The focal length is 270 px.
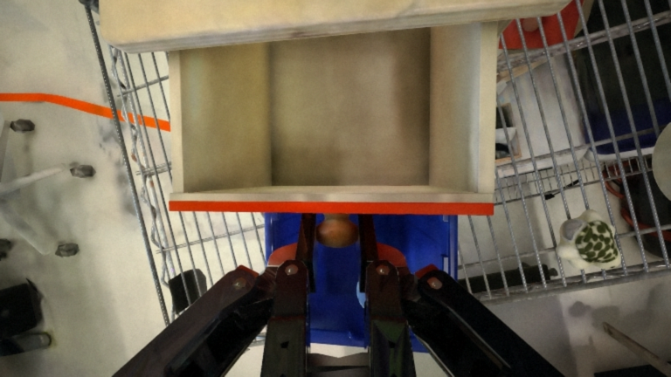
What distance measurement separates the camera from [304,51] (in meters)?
0.18

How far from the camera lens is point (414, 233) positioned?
0.28 meters

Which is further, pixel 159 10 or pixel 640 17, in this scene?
pixel 640 17

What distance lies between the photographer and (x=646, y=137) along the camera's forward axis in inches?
24.07

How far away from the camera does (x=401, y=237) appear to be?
316 mm

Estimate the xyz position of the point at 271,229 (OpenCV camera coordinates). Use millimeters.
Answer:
(-49, 32, 202)

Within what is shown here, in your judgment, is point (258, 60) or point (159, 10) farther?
point (258, 60)

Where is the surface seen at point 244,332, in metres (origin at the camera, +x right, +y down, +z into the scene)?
(-0.036, 0.057, 0.105)

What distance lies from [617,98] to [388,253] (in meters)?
0.82

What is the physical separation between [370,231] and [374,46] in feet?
0.40

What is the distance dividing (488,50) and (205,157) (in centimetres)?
11.3

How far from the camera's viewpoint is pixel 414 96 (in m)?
0.17

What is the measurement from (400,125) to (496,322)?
0.12m

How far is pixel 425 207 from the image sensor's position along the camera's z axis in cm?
8.7

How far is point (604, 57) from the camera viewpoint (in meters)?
0.60

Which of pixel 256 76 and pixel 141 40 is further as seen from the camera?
pixel 256 76

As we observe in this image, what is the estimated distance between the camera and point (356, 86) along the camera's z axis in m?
0.17

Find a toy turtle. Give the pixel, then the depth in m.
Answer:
[590, 230], 0.269 m
